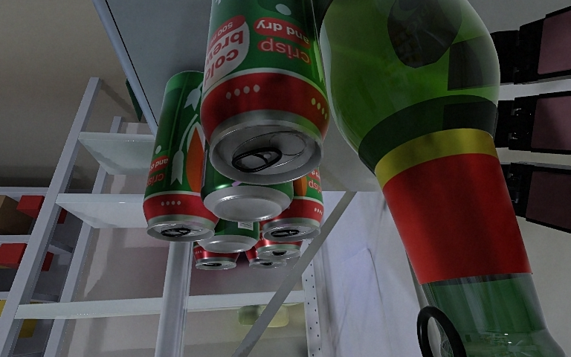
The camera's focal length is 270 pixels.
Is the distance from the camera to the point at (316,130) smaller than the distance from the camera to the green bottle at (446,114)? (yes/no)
no
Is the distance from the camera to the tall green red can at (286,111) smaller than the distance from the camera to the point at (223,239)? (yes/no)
yes
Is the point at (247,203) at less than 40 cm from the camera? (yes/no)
yes
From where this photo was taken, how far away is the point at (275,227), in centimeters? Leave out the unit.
23.1
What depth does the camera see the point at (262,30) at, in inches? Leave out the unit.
4.9
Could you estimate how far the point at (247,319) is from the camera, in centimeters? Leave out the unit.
117.5
